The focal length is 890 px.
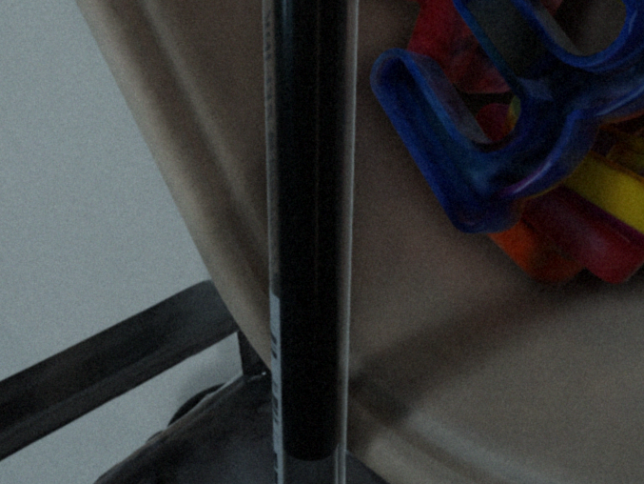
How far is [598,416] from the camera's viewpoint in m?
0.095

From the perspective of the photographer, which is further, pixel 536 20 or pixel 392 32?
pixel 392 32

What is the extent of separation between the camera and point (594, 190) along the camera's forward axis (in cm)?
9.8

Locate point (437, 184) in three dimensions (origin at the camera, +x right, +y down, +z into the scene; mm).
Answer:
(12, -6, 97)

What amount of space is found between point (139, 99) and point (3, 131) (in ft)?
0.458

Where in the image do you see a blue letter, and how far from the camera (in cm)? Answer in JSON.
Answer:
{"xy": [516, 18], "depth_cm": 9.1}

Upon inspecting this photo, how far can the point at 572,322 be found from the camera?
105 mm

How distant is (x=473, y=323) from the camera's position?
10.6 cm

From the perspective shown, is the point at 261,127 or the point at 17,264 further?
the point at 17,264

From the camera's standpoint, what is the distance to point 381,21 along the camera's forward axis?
0.112 metres

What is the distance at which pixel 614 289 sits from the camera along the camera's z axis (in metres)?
0.108

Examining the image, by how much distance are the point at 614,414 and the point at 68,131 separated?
14.7 cm

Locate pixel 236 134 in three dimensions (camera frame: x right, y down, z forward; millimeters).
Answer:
(-10, -12, 101)

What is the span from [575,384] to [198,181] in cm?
4.7

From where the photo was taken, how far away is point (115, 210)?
20.6 cm

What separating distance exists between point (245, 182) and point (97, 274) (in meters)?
0.133

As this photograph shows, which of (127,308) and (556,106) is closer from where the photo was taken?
(556,106)

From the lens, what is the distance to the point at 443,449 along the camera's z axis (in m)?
0.098
